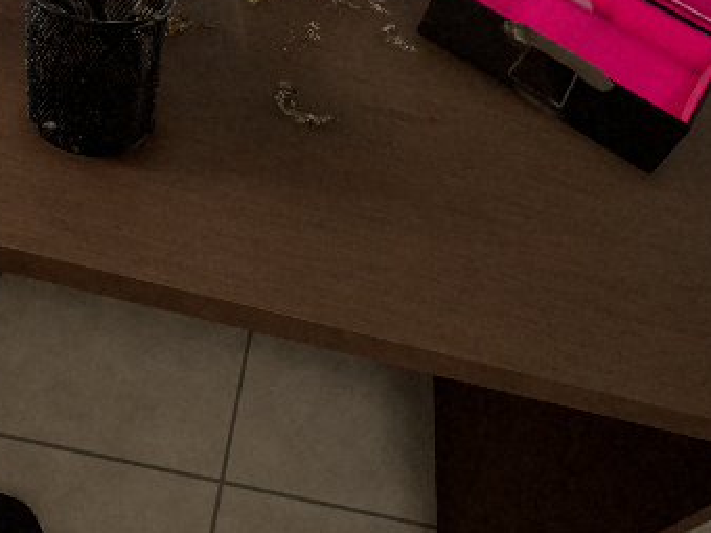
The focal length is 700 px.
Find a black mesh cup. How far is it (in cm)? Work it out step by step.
Pixel: (57, 103)
Edge pixels: (27, 54), (162, 47)
Size in the image = √((162 − 27)² + (54 − 47)²) = 135 px
Physical size ≈ 7.7 cm
Depth = focal length × physical size / size in the image = 700 × 7.7 / 135 = 39.9 cm
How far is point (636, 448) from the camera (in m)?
0.70
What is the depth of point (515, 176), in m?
0.55
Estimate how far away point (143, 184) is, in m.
0.44
